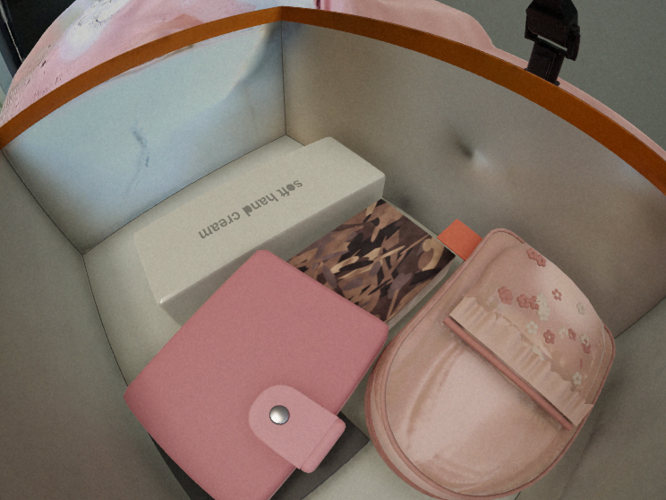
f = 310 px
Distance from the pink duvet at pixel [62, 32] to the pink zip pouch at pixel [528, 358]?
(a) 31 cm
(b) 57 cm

b

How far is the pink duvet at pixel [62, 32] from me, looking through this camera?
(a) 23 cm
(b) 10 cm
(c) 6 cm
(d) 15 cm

a

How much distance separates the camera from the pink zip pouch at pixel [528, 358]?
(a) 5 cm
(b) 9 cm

b

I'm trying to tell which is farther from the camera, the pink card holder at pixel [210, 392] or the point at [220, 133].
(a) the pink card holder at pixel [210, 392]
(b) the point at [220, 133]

b

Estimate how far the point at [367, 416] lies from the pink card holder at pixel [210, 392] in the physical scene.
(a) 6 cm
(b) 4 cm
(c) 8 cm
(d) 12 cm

a

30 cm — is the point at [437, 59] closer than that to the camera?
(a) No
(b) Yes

b

